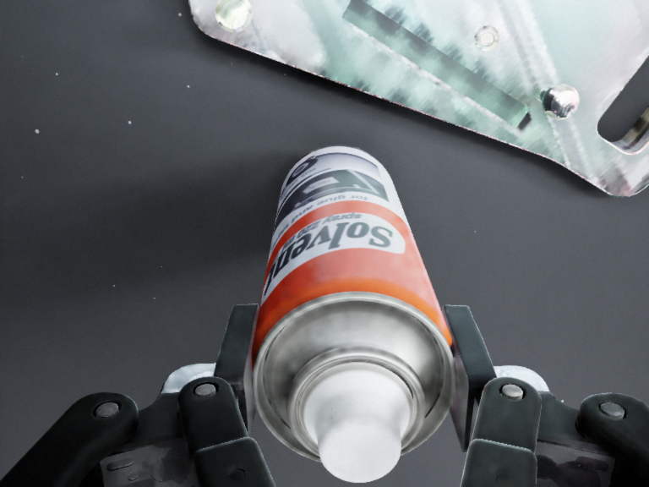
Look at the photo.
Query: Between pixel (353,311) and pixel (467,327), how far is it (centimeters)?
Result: 3.5 cm
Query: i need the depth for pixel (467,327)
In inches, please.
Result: 6.2 in
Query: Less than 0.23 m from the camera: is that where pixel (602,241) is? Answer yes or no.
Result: no
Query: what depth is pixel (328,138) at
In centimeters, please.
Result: 29.6 cm
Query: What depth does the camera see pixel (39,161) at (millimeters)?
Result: 302 mm
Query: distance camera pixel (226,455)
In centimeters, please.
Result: 10.5 cm
